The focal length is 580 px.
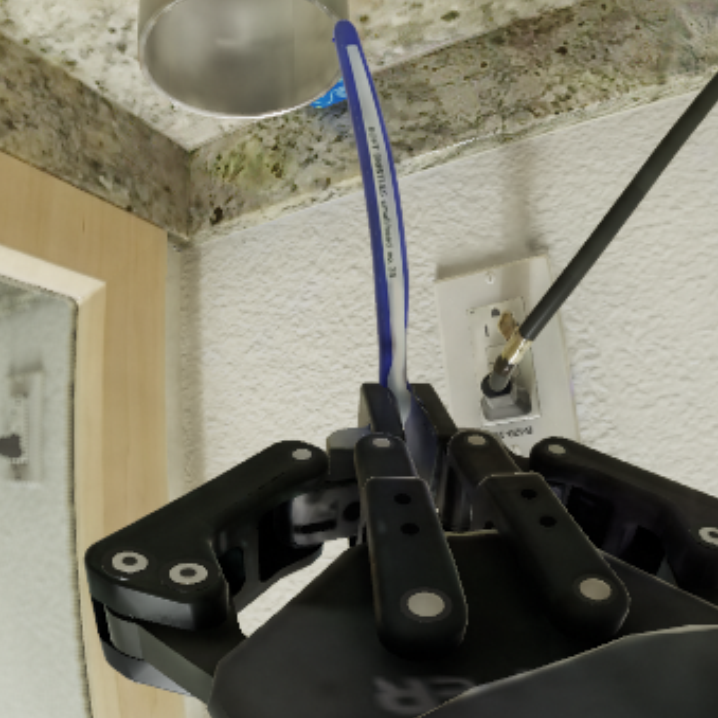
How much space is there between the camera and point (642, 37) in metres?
0.277

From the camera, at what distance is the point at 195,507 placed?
10.0 centimetres

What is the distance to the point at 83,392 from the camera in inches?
12.23

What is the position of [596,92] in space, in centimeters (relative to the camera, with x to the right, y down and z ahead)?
(13.9, -14.7, 28.8)

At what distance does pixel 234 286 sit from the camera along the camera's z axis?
0.404 m

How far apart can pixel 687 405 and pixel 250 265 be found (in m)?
0.294

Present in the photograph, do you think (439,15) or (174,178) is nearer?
(439,15)

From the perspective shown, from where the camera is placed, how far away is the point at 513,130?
311mm

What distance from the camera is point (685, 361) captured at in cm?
27.1

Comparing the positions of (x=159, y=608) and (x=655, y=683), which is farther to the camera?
(x=159, y=608)

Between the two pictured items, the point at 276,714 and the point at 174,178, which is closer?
the point at 276,714

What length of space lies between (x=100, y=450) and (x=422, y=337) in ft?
0.648

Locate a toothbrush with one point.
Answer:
[386,244]

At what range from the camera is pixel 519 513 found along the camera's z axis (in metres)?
0.098

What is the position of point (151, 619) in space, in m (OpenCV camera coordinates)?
(-0.031, 0.041, 0.080)

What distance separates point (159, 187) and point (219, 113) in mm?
187

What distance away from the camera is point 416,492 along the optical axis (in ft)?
0.337

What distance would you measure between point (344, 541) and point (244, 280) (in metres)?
0.191
